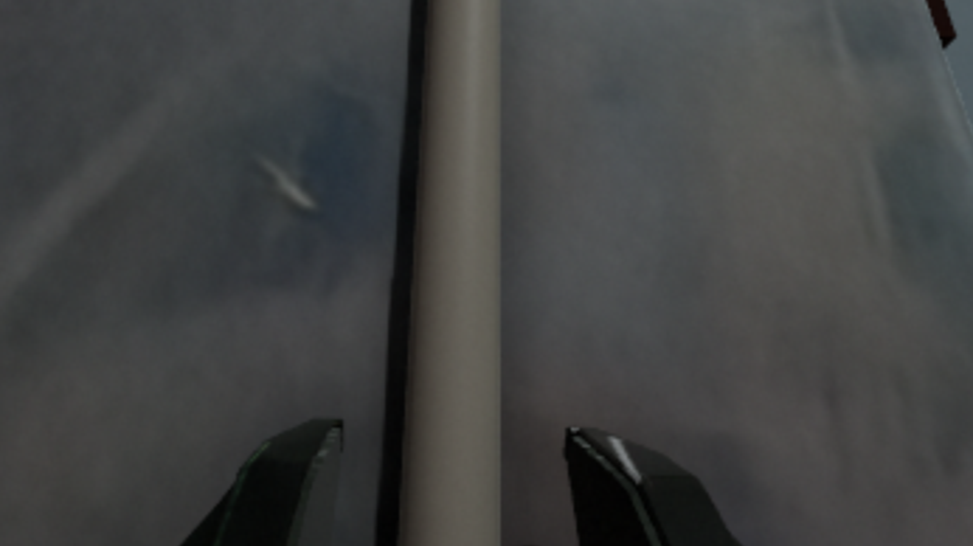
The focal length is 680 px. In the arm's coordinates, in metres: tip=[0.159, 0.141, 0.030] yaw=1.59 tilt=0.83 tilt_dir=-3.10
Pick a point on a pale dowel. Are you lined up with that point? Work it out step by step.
Pale dowel: pixel (465, 32)
Spot straight below the gripper: (453, 454)
Gap right in the picture ≈ 0.000 m
Gap up in the picture ≈ 0.082 m
Picture right, in the arm's axes = (cos(yaw), sin(yaw)) = (cos(1.59), sin(1.59)) = (-0.019, 1.000)
Picture up, in the arm's axes = (-sin(yaw), cos(yaw)) = (-1.000, -0.019)
Move = gap right × picture right + gap up × picture up = 0.000 × (-0.019, 1.000) + 0.082 × (-1.000, -0.019) = (-0.082, -0.002) m
Target = tip + move = (0.159, 0.141) + (-0.082, -0.002) = (0.077, 0.139) m
Length of the move = √((-0.082)² + (-0.002)²) = 0.082 m
Lined up (within 0.02 m)? 0.082 ≥ 0.02, so no
